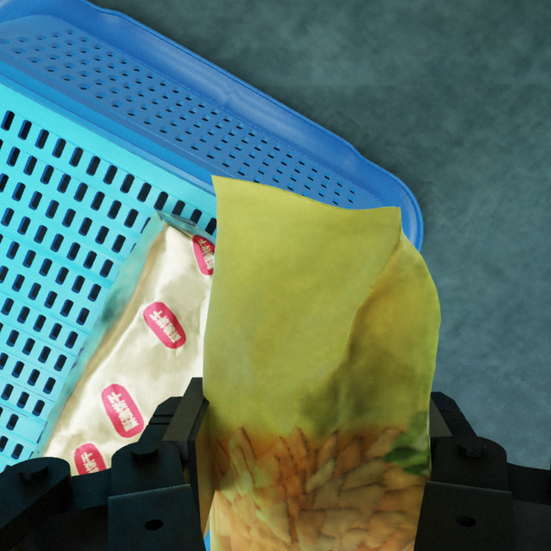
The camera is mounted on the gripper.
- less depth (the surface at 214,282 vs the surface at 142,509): The surface at 142,509.
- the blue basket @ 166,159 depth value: 0.25 meters.
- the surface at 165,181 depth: 0.25 meters.
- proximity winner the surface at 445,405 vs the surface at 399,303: The surface at 399,303.
